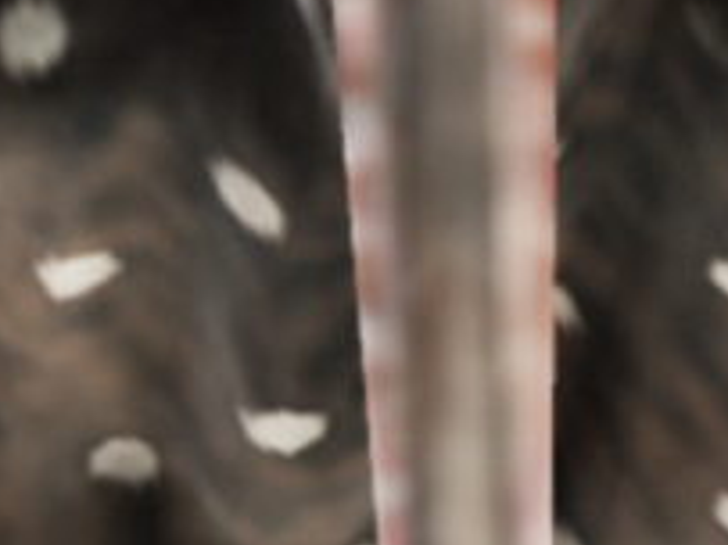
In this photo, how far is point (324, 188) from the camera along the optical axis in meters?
0.104

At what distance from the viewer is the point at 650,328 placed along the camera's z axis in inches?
4.78

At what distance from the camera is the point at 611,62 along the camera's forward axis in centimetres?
11.5

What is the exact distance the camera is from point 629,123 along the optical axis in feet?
0.384

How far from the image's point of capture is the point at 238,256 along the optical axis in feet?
0.362

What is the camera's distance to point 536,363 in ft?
0.270

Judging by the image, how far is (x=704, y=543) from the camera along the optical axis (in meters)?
0.123

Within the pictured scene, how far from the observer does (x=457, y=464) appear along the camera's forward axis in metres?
0.085

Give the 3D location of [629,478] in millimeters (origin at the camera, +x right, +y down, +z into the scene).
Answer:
(13, 10, 125)

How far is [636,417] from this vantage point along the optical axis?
4.88 inches
